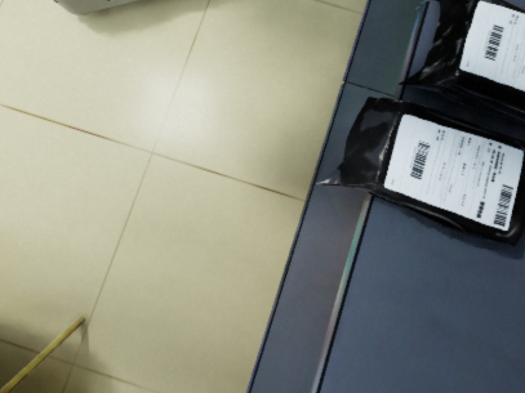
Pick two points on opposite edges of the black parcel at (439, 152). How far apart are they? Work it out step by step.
True span ≈ 12.7 cm
Edge pixels: (418, 214), (452, 115)
Span in pixels = √((452 − 418)² + (214 − 115)²) = 105 px
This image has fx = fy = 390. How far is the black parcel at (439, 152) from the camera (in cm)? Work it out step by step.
Depth = focal length × true span ÷ span in pixels = 390 × 12.7 ÷ 105 = 47.2 cm
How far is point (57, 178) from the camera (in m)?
1.130
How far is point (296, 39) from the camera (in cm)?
120.4
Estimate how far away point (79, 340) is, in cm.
106.7
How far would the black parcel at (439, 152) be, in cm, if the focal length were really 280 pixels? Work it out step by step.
Depth = focal length × true span ÷ span in pixels = 280 × 12.7 ÷ 105 = 33.9 cm
